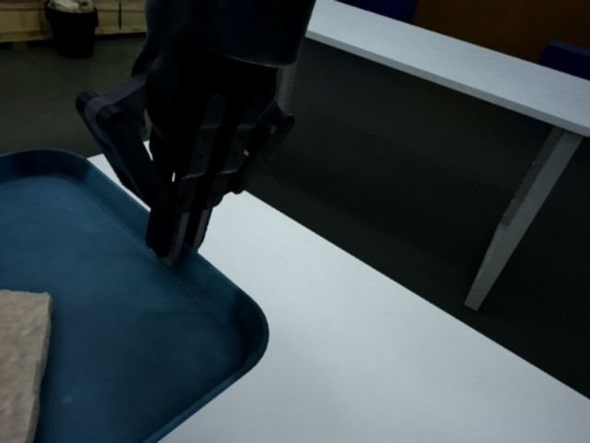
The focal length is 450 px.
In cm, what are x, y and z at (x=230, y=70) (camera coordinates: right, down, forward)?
(-3.1, -7.3, 21.6)

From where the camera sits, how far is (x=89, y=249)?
268 mm

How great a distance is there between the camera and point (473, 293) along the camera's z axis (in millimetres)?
1644

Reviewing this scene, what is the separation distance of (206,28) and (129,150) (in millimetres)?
62

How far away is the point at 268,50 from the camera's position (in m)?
0.192

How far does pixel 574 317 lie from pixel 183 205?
1.968 m

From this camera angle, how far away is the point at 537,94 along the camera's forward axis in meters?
1.428

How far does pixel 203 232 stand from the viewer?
0.892 feet

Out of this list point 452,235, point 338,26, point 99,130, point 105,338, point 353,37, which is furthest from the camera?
point 452,235

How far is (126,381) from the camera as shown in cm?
20.4

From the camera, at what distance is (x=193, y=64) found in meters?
0.198

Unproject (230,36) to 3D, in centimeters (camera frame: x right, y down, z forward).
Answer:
(-2.7, -7.6, 18.2)

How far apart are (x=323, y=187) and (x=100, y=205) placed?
6.351 ft

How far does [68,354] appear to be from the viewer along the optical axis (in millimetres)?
209

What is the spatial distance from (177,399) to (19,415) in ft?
0.203

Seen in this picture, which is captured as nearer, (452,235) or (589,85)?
(589,85)

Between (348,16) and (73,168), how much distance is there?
1.842m

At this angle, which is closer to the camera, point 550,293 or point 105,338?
point 105,338

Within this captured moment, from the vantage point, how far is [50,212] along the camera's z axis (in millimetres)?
288

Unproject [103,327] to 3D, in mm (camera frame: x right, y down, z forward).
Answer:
(-97, 53, 225)

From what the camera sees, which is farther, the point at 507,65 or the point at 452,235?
the point at 452,235

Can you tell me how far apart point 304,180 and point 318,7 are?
784 mm

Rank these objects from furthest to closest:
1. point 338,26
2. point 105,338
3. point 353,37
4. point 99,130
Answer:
1. point 338,26
2. point 353,37
3. point 105,338
4. point 99,130
